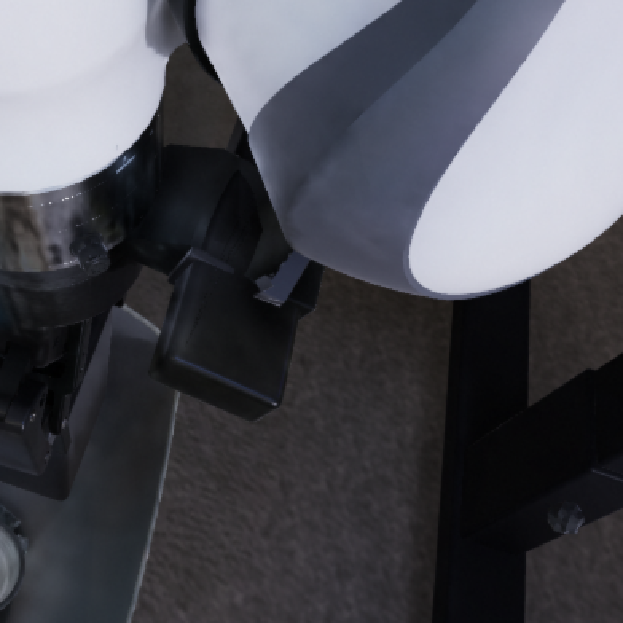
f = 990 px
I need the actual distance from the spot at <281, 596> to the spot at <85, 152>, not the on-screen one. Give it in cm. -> 63.3
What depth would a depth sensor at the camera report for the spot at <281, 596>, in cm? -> 83.2
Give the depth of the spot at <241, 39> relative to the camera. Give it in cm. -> 21.9
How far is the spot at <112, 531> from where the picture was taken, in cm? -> 55.7
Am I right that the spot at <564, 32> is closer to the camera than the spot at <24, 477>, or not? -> Yes.
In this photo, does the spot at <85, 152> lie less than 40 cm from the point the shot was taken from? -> Yes.
